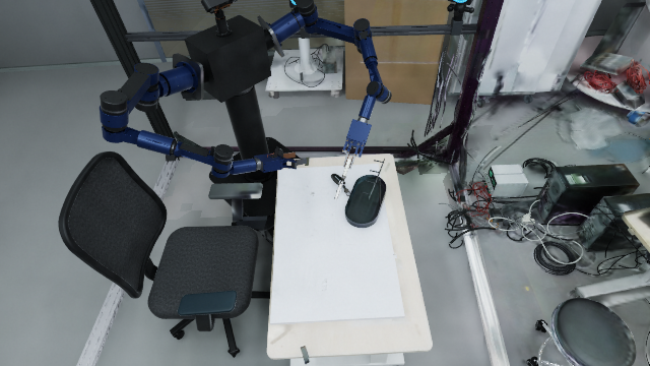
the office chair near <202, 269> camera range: 1.9 meters
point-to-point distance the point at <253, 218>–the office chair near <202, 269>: 0.4 meters
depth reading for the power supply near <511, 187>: 2.5 meters
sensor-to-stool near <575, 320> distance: 1.6 meters
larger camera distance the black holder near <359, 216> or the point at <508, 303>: the point at <508, 303>
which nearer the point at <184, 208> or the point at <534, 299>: the point at <534, 299>
